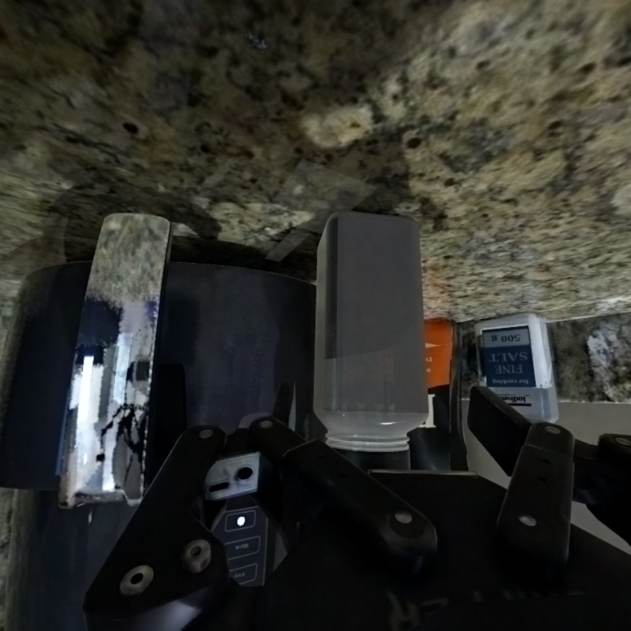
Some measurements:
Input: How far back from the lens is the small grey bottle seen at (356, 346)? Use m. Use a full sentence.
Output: Looking through the camera, the small grey bottle seen at (356, 346) is about 0.176 m away.
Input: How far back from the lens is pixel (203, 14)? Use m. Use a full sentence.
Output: Looking through the camera, pixel (203, 14) is about 0.098 m away.
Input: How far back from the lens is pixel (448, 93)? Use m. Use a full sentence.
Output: Looking through the camera, pixel (448, 93) is about 0.121 m away.
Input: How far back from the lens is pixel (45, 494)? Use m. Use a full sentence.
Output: Looking through the camera, pixel (45, 494) is about 0.229 m away.
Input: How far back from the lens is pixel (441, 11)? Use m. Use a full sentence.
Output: Looking through the camera, pixel (441, 11) is about 0.096 m away.
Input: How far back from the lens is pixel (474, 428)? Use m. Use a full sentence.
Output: Looking through the camera, pixel (474, 428) is about 0.152 m away.
